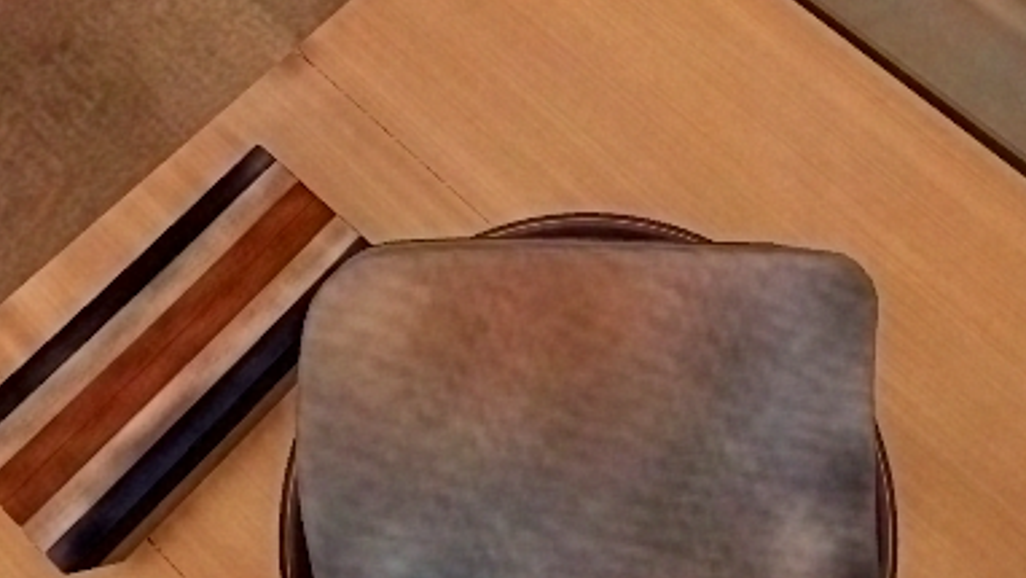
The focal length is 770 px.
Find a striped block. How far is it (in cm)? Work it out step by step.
Pixel: (240, 318)
Opposite edges: (102, 288), (243, 439)
Apparent span = √((243 - 102)² + (439 - 288)²) = 207 px
Physical span ≈ 6.4 cm
Distance from the camera = focal length × physical span / apparent span = 770 × 6.4 / 207 = 23.8 cm
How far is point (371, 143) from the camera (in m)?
0.28
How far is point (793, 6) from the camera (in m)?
0.30
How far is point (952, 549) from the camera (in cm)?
25.3
